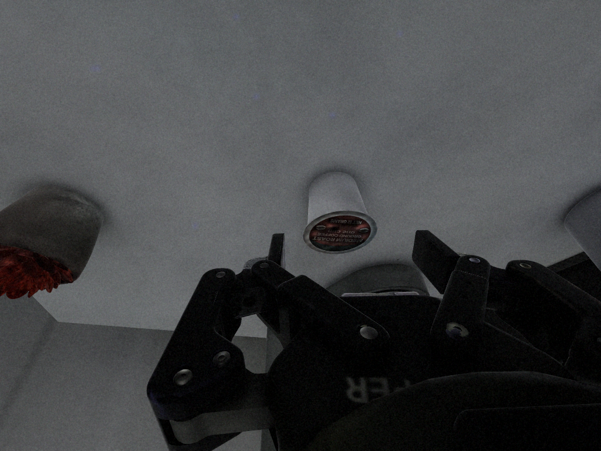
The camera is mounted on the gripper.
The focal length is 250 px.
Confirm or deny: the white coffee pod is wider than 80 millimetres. No
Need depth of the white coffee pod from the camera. Approx. 161 millimetres
